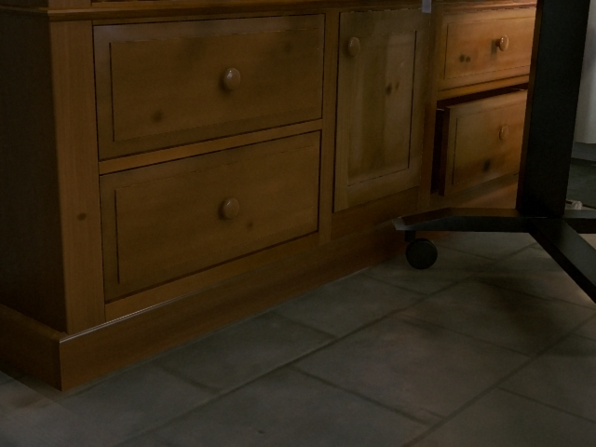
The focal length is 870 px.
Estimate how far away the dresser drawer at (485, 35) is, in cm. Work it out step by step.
True size ≈ 19.4 cm
Endpoints: (484, 10), (489, 80)
Size in the image = √((489 − 484)² + (80 − 10)²) = 70 px
Depth = focal length × true size ÷ size in the image = 870 × 19.4 ÷ 70 = 241.1 cm
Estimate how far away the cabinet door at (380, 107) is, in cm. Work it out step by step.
True size ≈ 42.7 cm
Endpoints: (377, 198), (384, 10)
Size in the image = √((384 − 377)² + (198 − 10)²) = 188 px
Depth = focal length × true size ÷ size in the image = 870 × 42.7 ÷ 188 = 197.6 cm
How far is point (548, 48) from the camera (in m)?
1.889
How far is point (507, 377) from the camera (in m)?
1.533
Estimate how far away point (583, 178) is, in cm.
293.8
